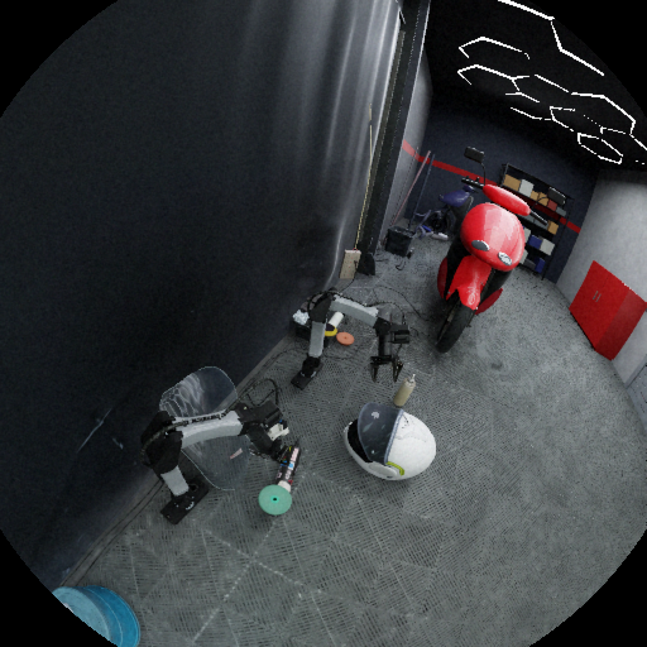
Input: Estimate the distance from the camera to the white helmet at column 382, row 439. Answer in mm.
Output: 813 mm
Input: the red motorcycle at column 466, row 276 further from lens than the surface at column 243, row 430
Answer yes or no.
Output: yes
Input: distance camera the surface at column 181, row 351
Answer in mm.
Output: 707 mm
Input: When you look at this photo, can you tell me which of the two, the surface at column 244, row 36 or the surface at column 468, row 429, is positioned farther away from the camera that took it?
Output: the surface at column 468, row 429
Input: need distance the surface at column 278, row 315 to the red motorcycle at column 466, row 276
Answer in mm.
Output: 1081 mm
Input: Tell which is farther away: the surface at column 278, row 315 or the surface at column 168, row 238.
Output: the surface at column 278, row 315
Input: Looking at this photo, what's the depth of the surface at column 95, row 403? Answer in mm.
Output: 410 mm
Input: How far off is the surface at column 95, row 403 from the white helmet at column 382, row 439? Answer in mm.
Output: 835 mm
